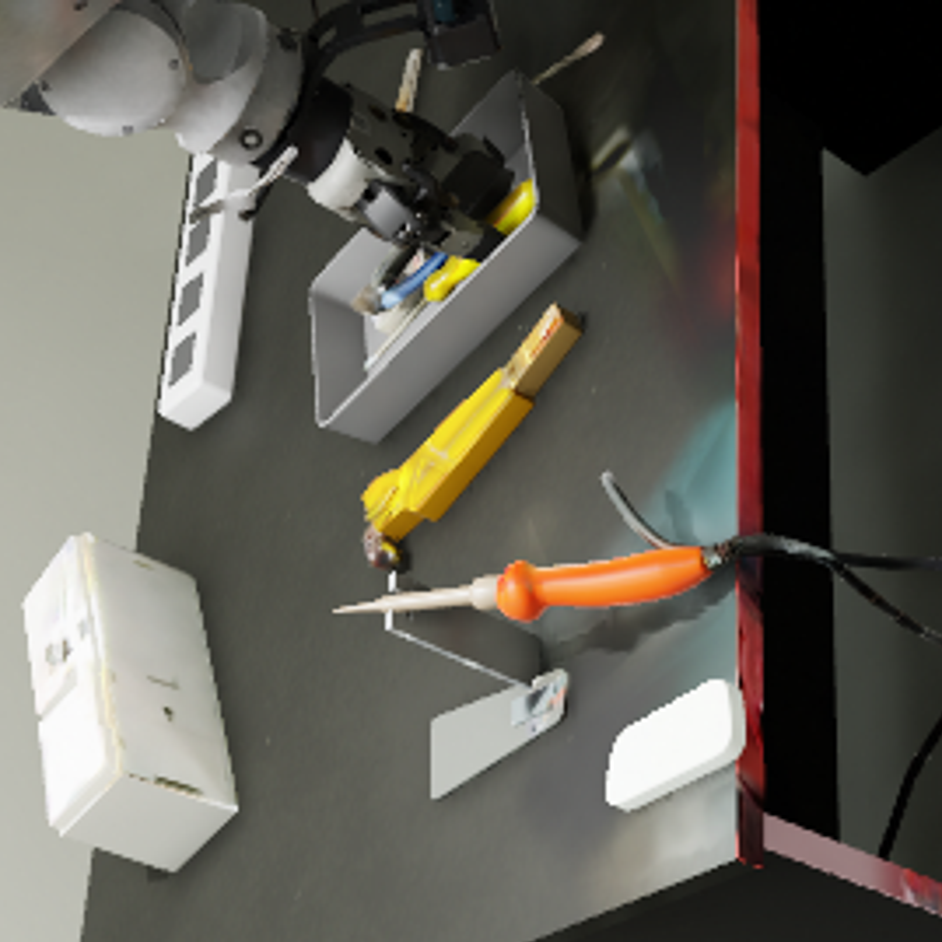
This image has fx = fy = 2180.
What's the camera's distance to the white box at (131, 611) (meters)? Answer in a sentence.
From the viewpoint of this photo, the white box at (131, 611) is 1.40m away.

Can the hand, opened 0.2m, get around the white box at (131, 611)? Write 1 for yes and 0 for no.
1

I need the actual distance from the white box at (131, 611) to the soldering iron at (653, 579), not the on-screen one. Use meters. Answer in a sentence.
The soldering iron at (653, 579) lies at a distance from the white box at (131, 611) of about 0.50m.

